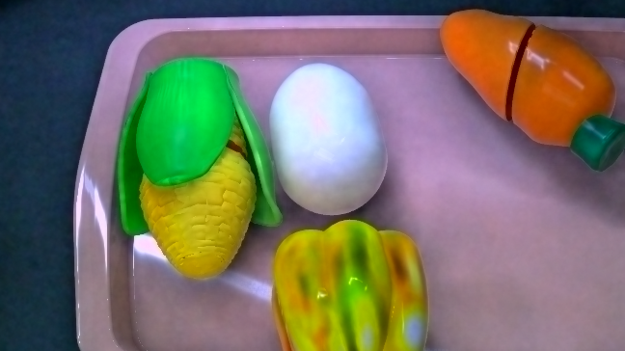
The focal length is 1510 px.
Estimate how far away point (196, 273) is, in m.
0.499
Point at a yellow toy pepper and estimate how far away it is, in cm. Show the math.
Position in the image: (357, 323)
Endpoints: (279, 300), (429, 300)
Size in the image = 429 - 279 = 150 px
Physical size ~ 4.6 cm
Depth = focal length * physical size / size in the image = 1510 * 4.6 / 150 = 46.3 cm
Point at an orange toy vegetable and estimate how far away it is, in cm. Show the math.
Position in the image: (562, 84)
Endpoints: (551, 144), (595, 57)
Size in the image = sqrt((595 - 551)**2 + (144 - 57)**2) = 97 px
Physical size ~ 3.4 cm
Depth = focal length * physical size / size in the image = 1510 * 3.4 / 97 = 52.9 cm
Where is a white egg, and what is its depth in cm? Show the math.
Position in the image: (319, 172)
Endpoints: (311, 63), (341, 213)
Size in the image = sqrt((341 - 311)**2 + (213 - 63)**2) = 153 px
Physical size ~ 5.4 cm
Depth = focal length * physical size / size in the image = 1510 * 5.4 / 153 = 53.3 cm
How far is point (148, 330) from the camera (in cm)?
50.8
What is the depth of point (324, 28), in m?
0.565
